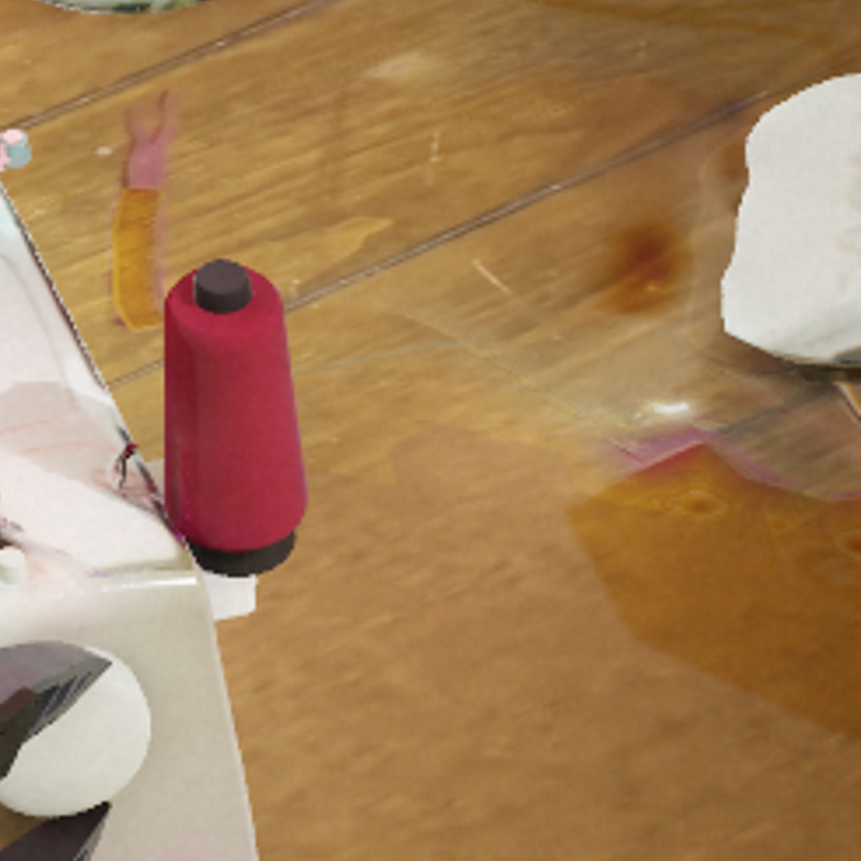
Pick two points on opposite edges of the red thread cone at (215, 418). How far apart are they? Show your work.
Physical span ≈ 4.7 cm
Edges: (165, 418), (297, 418)
Span in pixels = 297 − 165 = 132 px
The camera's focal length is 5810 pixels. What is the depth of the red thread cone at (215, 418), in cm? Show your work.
Distance from the camera = focal length × physical span / span in pixels = 5810 × 4.7 / 132 = 206.9 cm
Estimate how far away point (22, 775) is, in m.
2.062
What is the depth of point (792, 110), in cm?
273.0
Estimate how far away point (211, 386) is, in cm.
202.9
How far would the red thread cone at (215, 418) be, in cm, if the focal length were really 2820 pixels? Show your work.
Distance from the camera = focal length × physical span / span in pixels = 2820 × 4.7 / 132 = 100.4 cm
